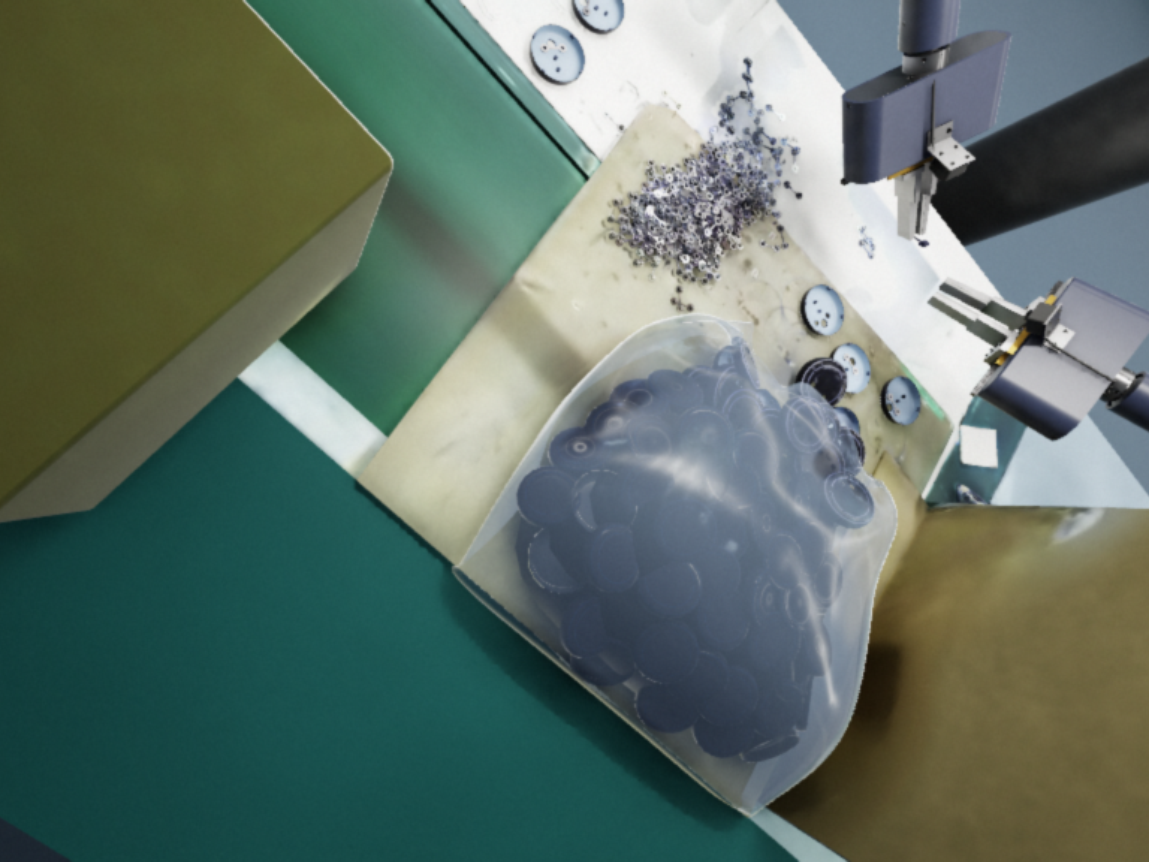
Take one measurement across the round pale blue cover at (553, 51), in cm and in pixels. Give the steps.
Physical size ≈ 6.6 cm
Edge pixels: (534, 32), (578, 77)
Apparent size = √((578 − 534)² + (77 − 32)²) = 63 px
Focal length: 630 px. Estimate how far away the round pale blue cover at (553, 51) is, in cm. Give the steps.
Distance from the camera = focal length × physical size ÷ apparent size = 630 × 6.6 ÷ 63 = 66.0 cm
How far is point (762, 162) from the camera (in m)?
0.799
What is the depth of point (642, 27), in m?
0.748
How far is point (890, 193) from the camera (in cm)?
88.2
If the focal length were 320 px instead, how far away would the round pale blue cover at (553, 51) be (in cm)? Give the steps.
Distance from the camera = focal length × physical size ÷ apparent size = 320 × 6.6 ÷ 63 = 33.5 cm
